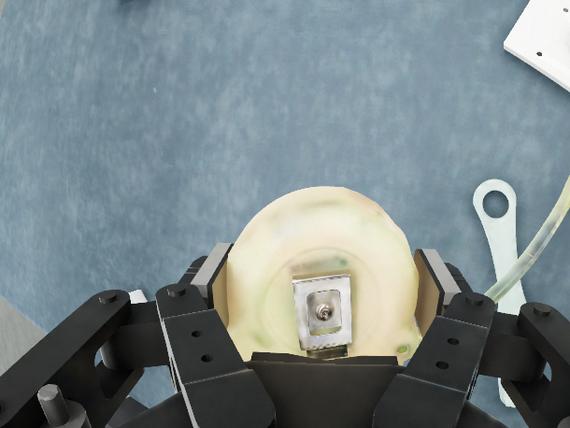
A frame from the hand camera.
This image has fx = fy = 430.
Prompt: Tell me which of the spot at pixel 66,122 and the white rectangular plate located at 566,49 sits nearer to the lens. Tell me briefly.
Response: The nearer one is the white rectangular plate located at 566,49.

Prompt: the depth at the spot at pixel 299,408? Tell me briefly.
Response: I'd estimate 7 cm.

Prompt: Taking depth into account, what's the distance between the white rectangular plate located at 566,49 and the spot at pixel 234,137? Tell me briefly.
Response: Roughly 27 cm.

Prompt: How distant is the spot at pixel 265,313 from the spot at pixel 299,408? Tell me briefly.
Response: About 7 cm.

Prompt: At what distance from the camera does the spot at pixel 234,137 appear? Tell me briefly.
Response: The depth is 36 cm.

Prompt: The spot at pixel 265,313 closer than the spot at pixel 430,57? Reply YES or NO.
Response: YES

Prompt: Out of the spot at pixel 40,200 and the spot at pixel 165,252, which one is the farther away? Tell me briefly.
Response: The spot at pixel 40,200 is deeper.

